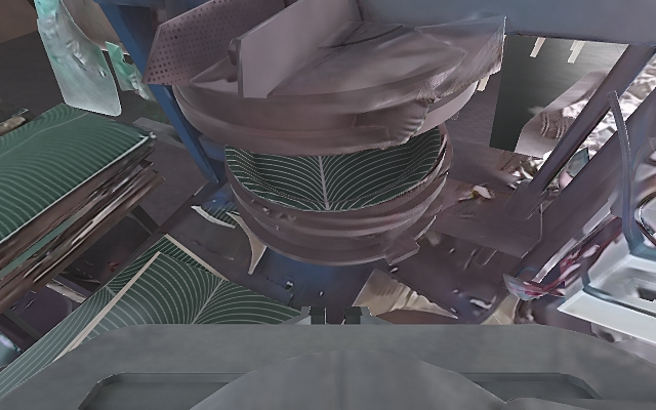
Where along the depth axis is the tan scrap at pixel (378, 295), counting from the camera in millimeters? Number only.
447
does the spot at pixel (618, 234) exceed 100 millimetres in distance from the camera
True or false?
true
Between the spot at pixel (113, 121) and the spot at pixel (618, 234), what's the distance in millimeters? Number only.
853
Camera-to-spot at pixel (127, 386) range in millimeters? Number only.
81
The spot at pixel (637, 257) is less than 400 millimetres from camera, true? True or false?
true
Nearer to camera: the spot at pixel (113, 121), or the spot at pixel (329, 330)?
spot at pixel (329, 330)
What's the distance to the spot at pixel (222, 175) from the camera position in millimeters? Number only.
650
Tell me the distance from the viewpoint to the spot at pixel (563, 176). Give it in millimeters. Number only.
590
